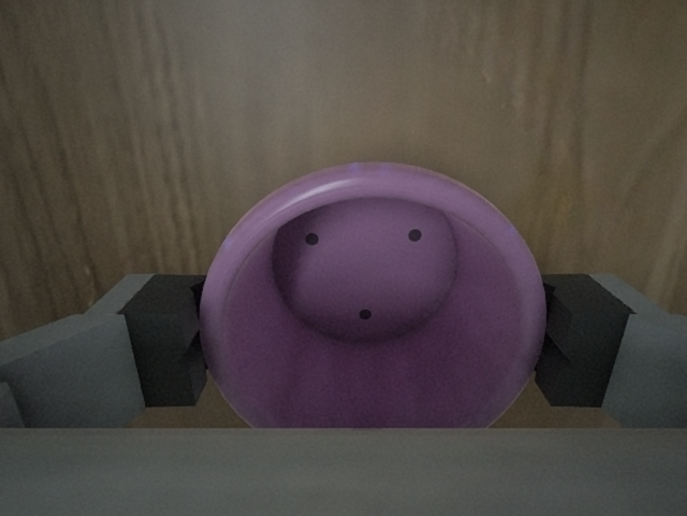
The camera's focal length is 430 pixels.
* **distance pixel x=283, y=176 to the purple cup at x=379, y=317:** 47 mm
* **proximity winner pixel x=250, y=127 vs pixel x=360, y=168:** pixel x=360, y=168
* **range to the purple cup at x=379, y=317:** 109 mm
* **pixel x=283, y=176 distance to camera:** 118 mm
* **camera-to-pixel x=476, y=273 distance:** 90 mm
